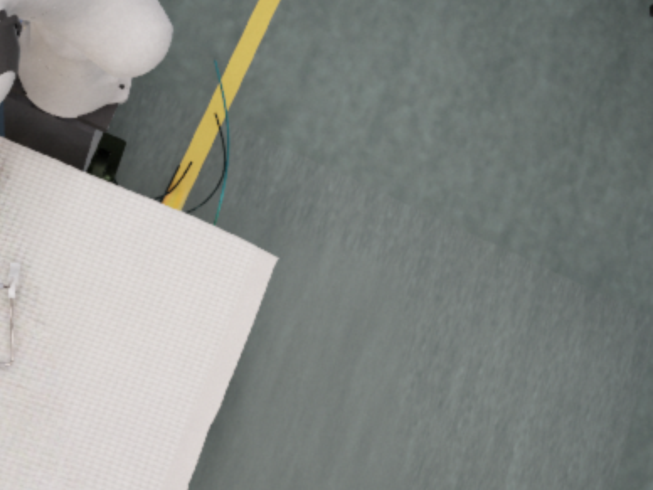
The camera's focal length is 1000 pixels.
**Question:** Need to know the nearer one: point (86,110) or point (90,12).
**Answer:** Point (90,12).

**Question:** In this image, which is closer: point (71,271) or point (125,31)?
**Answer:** Point (125,31), I think.

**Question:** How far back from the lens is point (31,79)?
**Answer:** About 1.45 metres.

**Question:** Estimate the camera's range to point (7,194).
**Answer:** I'd say 1.47 metres.

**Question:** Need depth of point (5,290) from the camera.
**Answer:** Close to 1.44 metres.

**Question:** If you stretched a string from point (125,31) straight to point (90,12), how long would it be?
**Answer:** Estimated: 0.06 metres.

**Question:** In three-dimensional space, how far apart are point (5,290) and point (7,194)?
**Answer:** Straight line: 0.14 metres.

